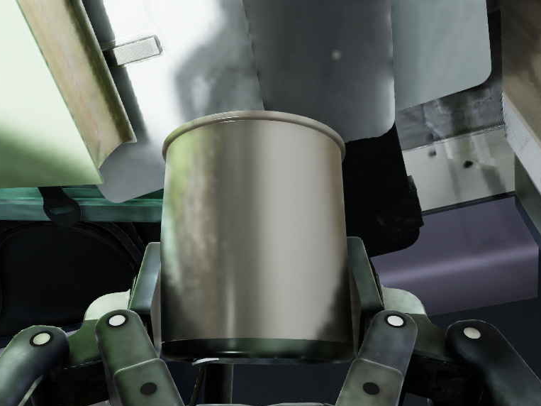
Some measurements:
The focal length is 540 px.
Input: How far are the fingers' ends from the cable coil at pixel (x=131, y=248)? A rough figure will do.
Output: The distance separating the cable coil at pixel (x=131, y=248) from the fingertips is 0.20 m.
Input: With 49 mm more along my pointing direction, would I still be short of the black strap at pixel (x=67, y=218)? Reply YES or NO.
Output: YES
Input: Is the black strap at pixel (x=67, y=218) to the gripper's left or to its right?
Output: Aligning the TCP with the black strap at pixel (x=67, y=218) requires a shift to the left.
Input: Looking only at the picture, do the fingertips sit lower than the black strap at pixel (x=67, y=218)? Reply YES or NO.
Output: YES.
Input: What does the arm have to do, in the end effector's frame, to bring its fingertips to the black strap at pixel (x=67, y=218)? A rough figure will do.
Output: In the tool frame, the offset from the fingertips to the black strap at pixel (x=67, y=218) is 0.11 m left, 0.04 m down and 0.11 m forward.
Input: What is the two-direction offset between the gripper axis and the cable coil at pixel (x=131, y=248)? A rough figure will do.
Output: The alignment correction needed for the cable coil at pixel (x=131, y=248) in the tool frame is 0.08 m left and 0.10 m down.
